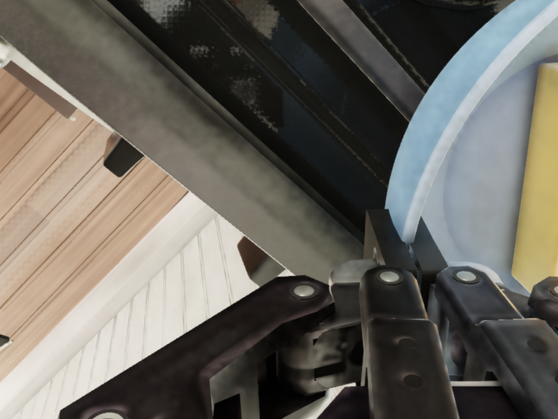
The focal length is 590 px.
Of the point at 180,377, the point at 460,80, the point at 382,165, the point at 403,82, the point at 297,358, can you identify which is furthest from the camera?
the point at 382,165

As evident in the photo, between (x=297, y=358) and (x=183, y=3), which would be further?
(x=183, y=3)

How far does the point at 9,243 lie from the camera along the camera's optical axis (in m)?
1.180

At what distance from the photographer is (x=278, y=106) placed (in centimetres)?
23.6

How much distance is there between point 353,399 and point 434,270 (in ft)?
0.157

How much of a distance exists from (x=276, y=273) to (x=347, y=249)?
9.7 cm

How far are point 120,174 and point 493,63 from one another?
0.194m

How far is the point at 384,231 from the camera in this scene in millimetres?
151

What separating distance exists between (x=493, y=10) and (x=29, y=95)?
988 millimetres

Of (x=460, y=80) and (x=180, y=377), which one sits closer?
(x=180, y=377)

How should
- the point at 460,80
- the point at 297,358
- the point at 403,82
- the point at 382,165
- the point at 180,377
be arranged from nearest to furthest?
the point at 180,377
the point at 297,358
the point at 460,80
the point at 403,82
the point at 382,165

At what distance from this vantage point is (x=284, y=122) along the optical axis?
0.239m

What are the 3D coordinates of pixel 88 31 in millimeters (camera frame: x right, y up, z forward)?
(-57, 53, 181)

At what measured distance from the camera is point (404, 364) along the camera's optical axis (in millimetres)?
90

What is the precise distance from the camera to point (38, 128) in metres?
1.107

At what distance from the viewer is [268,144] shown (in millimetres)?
242

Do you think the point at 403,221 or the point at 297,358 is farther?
the point at 403,221

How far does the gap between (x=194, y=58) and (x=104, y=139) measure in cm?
96.0

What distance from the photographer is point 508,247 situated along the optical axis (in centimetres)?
22.6

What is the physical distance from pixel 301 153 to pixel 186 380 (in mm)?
163

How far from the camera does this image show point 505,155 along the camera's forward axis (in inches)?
8.29

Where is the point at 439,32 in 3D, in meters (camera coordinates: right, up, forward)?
(0.072, 0.079, 0.266)

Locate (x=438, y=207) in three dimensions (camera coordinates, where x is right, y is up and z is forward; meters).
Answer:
(0.058, 0.001, 0.214)
